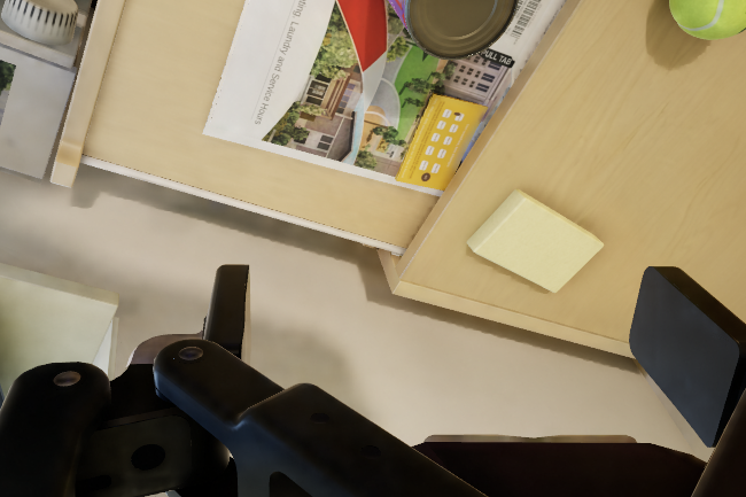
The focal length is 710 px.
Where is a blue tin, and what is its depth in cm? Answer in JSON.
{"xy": [466, 20], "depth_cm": 46.0}
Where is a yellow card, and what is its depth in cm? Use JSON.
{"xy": [461, 118], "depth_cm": 62.7}
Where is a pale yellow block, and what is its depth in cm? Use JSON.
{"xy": [550, 263], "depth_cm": 68.5}
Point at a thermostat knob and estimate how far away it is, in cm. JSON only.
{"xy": [30, 17], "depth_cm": 62.5}
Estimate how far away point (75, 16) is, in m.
0.649
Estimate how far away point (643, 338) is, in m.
0.156
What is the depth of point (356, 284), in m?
0.861
